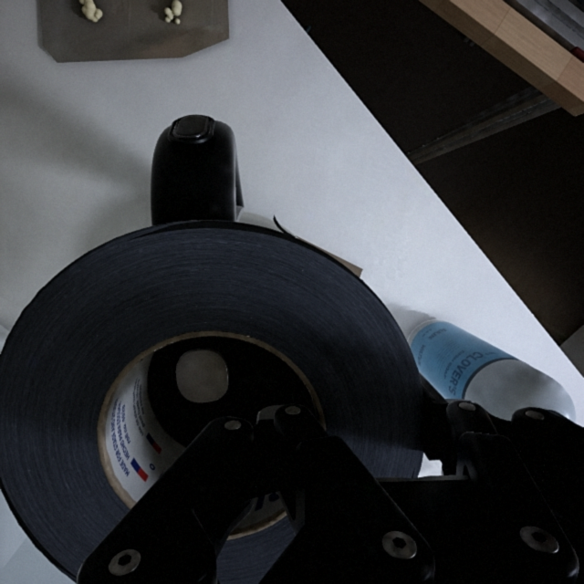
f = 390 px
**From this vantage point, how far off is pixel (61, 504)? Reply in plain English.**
Its depth is about 136 mm.

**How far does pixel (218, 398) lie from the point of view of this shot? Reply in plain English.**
Looks like 184 mm.

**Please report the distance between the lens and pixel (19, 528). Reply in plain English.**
The depth is 246 mm.

